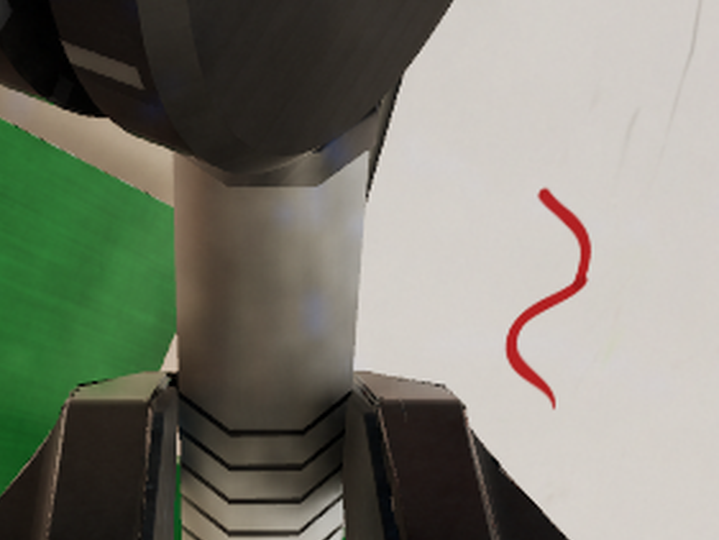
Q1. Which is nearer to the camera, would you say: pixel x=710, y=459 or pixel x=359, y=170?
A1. pixel x=359, y=170

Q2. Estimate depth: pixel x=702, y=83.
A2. 428 mm

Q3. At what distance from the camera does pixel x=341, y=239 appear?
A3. 162 mm

